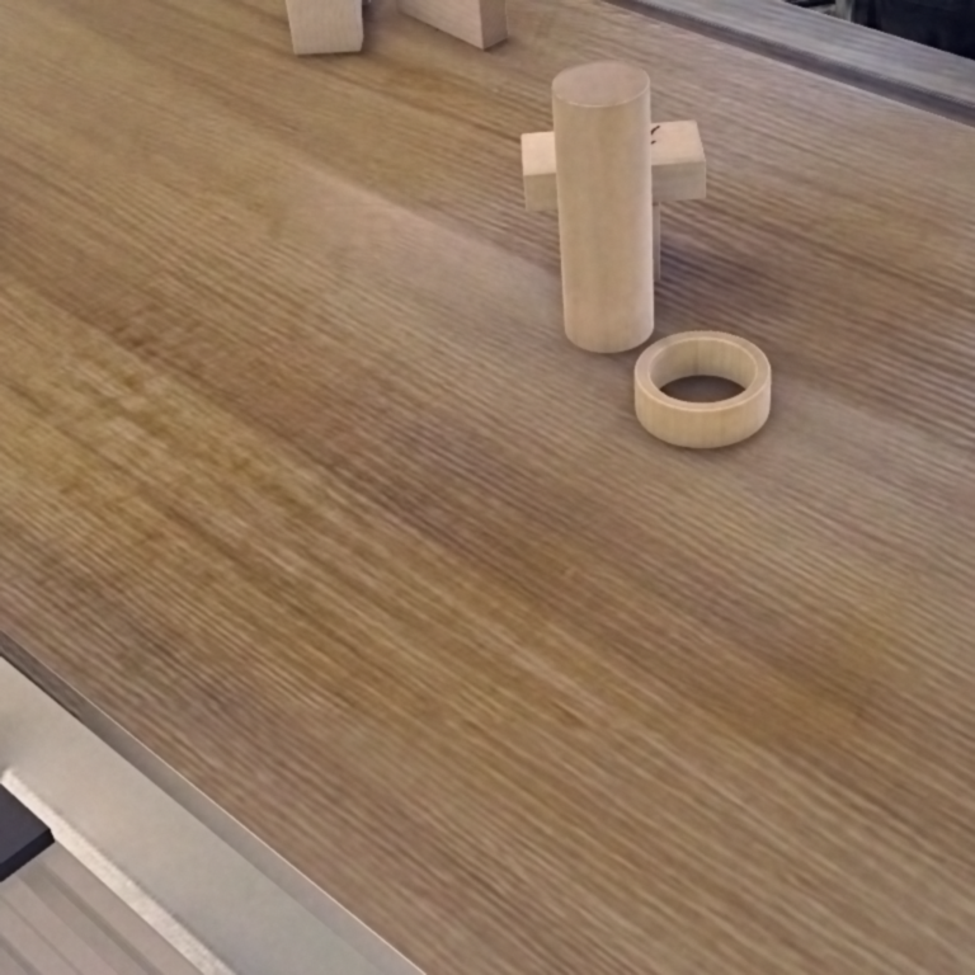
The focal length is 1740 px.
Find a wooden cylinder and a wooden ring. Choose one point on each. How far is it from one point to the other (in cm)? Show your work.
Wooden cylinder: pixel (604, 318), depth ~ 56.8 cm
Wooden ring: pixel (734, 420), depth ~ 53.0 cm
Difference across the image ~ 5.1 cm
Depth difference = 56.8 - 53.0 = 3.8 cm
Straight-line distance = sqrt(difference across the image**2 + depth difference**2) = sqrt(5.1**2 + 3.8**2) = 6.4 cm
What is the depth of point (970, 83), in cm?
67.8
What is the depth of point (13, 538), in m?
0.530
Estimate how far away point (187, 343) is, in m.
0.601
